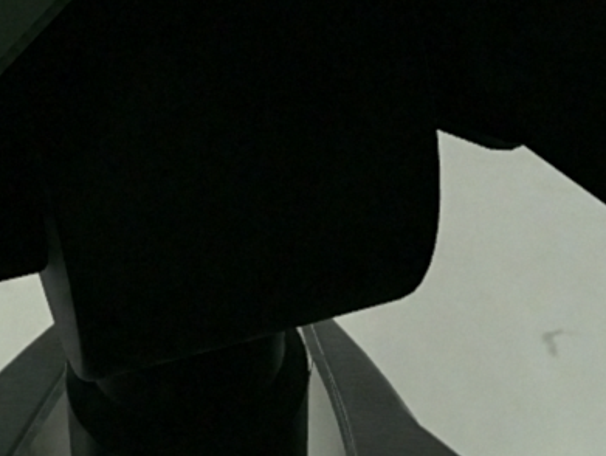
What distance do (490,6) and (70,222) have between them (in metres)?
0.02

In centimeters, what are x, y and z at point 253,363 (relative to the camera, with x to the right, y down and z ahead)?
(-0.3, 0.9, 9.0)

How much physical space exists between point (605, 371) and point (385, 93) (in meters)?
0.27

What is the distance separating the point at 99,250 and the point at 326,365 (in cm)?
6.6

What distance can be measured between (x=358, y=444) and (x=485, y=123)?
3.9cm

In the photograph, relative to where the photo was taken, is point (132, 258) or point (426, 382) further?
point (426, 382)

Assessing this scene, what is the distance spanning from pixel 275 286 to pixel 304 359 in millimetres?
30

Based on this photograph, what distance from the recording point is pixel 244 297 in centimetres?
6.9

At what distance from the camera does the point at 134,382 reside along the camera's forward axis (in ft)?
0.29

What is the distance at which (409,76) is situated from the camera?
0.217 feet

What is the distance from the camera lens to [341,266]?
7.0 centimetres

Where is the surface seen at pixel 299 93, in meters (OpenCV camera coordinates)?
(0.000, -0.006, 0.065)

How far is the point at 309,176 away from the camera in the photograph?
0.216 feet

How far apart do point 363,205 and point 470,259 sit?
0.27 m

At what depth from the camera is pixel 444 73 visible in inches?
2.88

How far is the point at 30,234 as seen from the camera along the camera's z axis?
0.228ft

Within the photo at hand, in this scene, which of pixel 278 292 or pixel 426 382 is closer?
pixel 278 292

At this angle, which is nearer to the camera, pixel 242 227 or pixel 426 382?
pixel 242 227

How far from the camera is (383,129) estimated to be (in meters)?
0.07

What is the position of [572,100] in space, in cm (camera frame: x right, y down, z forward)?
(1.3, -0.6, 6.7)

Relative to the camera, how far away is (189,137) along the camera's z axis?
64mm
